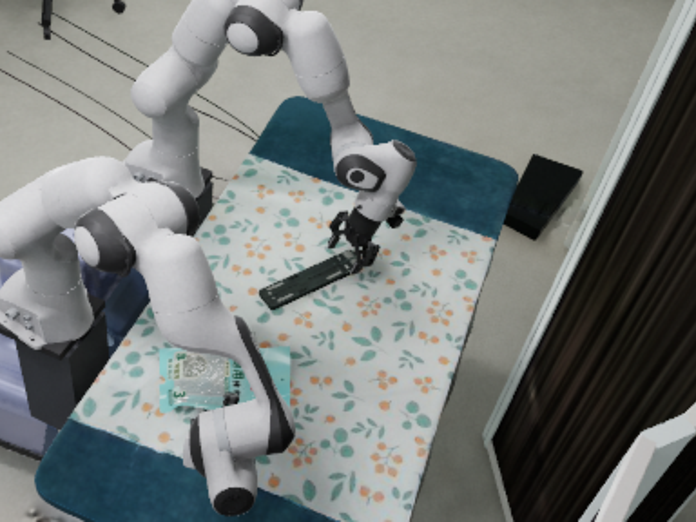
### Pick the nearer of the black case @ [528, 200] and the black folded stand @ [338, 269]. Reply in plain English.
The black folded stand, it seems.

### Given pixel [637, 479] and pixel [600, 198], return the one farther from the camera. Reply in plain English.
That's pixel [600, 198].

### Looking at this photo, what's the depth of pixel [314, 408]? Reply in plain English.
1.93 m.

